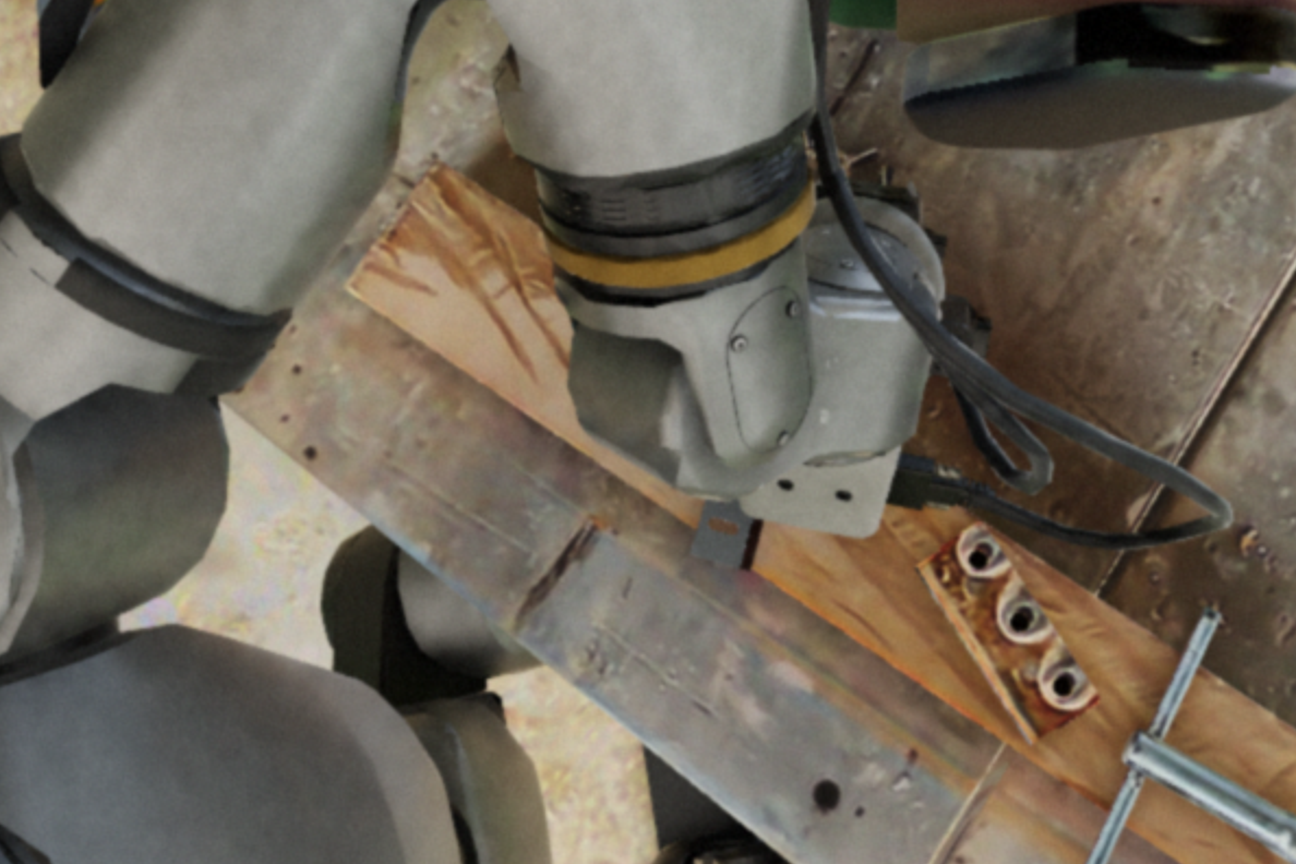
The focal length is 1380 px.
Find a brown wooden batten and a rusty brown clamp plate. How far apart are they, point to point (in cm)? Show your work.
Brown wooden batten: pixel (880, 579), depth ≈ 50.7 cm
Rusty brown clamp plate: pixel (1020, 646), depth ≈ 49.2 cm
Difference in the image plane ≈ 5.3 cm
Depth difference = 50.7 − 49.2 = 1.5 cm
Straight-line distance = √(difference in the image plane² + depth difference²) = √(5.3² + 1.5²) = 5.5 cm
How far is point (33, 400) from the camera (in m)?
0.264
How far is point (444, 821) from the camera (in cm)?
48.7
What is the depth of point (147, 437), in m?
0.296
